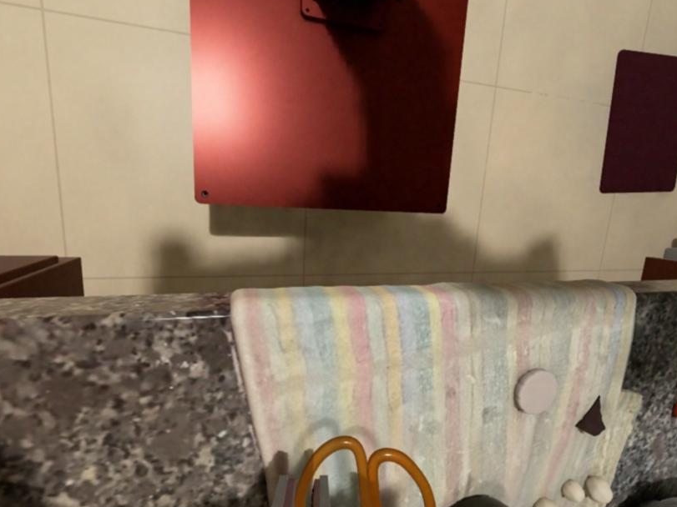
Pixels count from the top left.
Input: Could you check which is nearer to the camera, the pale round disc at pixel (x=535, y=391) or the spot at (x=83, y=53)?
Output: The pale round disc at pixel (x=535, y=391) is nearer.
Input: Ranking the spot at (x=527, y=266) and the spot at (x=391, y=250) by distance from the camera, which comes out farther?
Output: I think the spot at (x=527, y=266).
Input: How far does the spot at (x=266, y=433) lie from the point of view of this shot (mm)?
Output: Depth: 171mm.
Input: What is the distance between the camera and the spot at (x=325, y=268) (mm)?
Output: Approximately 1020mm.
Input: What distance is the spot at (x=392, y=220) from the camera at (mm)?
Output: Maybe 1067mm.
